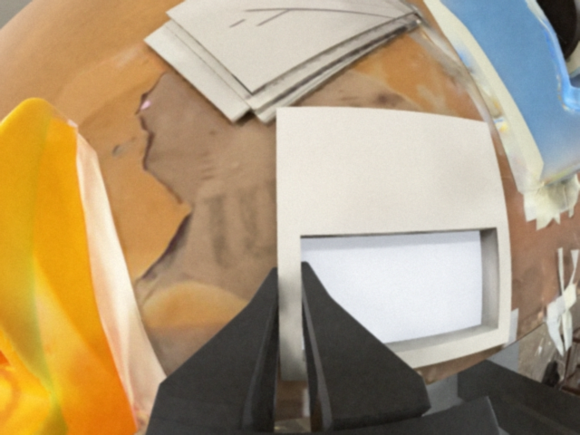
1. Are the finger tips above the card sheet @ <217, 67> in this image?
No.
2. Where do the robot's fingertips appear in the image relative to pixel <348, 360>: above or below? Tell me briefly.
In the image, the robot's fingertips are above pixel <348, 360>.
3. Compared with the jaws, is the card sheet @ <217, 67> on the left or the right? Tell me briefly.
My answer: left.
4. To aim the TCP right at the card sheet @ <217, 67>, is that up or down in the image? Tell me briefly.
Up, in the image.
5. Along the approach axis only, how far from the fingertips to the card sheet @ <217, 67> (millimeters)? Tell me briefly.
Close to 76 mm.
